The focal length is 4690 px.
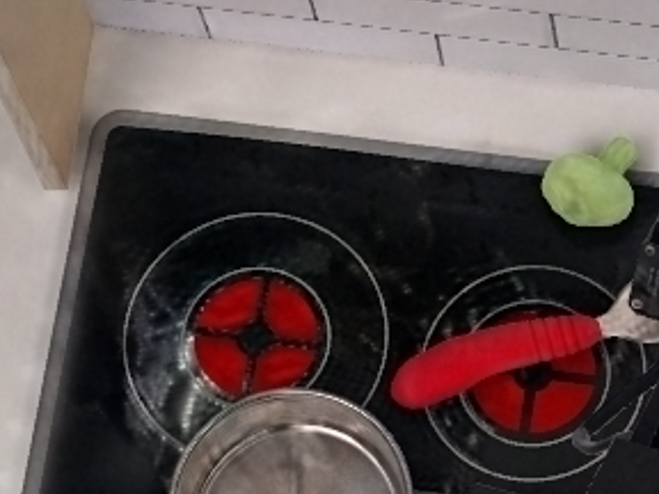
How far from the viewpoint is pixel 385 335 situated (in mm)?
1910

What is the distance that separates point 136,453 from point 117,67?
170 millimetres

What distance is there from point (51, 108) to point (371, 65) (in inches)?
5.57

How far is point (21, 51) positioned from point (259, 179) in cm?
14.4

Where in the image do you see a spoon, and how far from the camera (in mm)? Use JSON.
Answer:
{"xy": [415, 376], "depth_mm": 1890}

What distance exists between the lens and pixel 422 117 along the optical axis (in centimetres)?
194.4

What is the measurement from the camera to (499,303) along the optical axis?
1910 millimetres

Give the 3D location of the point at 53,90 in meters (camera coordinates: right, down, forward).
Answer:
(-0.111, -0.063, 1.902)

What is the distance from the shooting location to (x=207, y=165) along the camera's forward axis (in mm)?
1942

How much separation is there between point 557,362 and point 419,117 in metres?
0.123

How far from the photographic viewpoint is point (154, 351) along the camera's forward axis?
1919 millimetres

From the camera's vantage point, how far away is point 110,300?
192.8 centimetres

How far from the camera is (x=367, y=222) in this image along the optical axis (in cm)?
192.7

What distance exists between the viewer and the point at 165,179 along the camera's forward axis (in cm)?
194.2

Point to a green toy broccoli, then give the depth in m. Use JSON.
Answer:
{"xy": [600, 193], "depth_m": 1.891}

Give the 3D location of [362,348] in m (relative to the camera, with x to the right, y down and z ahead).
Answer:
(0.013, 0.041, 1.909)
